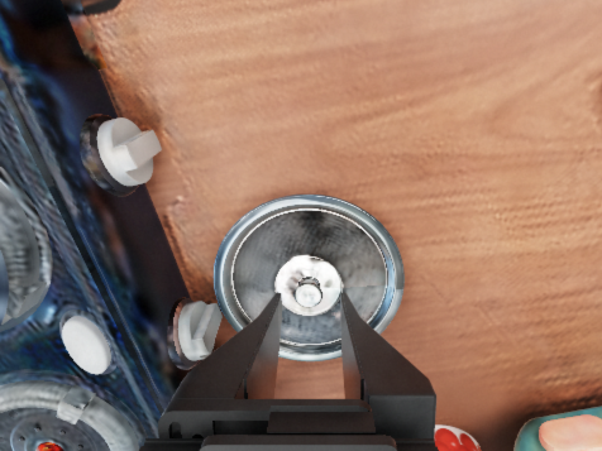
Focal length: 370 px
To center the spot at pixel (503,438) on the gripper's axis, what sideways and vertical motion is required? Report lengths in cm. 12.1 right; 10.6 down
To center the spot at pixel (299,355) on the gripper's axis, what sideways and vertical motion is required? Report lengths in cm. 0.7 left; 3.8 down
How far in the gripper's pointing direction does the spot at pixel (503,438) lie beyond the fingertips? Report lengths in cm. Leave out the unit. 3.0
please estimate depth for the spot at pixel (299,355)
Report lengths in cm. Leave out the unit. 20.8
